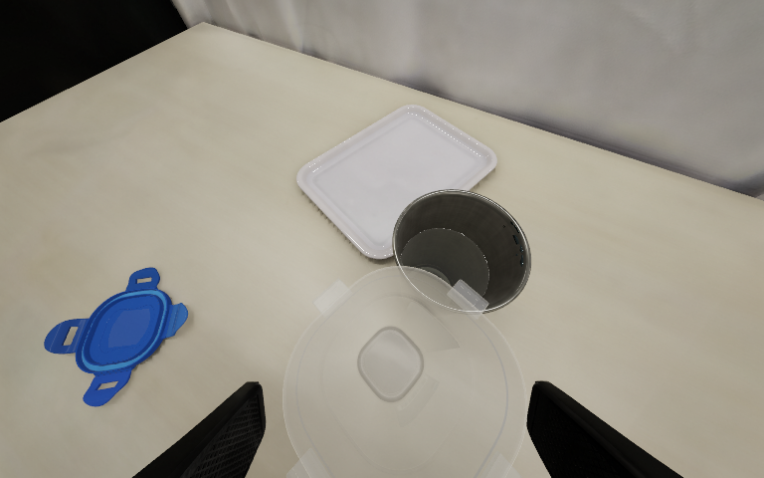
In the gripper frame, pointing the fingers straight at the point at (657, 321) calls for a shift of 290 mm right and 59 mm down.
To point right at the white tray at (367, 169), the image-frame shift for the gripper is up.
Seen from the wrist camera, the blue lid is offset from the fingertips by 286 mm left.
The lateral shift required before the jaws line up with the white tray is 27 mm left.
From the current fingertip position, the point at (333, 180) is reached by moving 76 mm left, 92 mm up and 270 mm forward.
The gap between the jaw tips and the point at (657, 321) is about 331 mm.
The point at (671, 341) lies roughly 333 mm from the fingertips.
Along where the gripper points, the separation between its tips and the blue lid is 139 mm.
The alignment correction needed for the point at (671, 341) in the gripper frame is 295 mm right and 74 mm down.
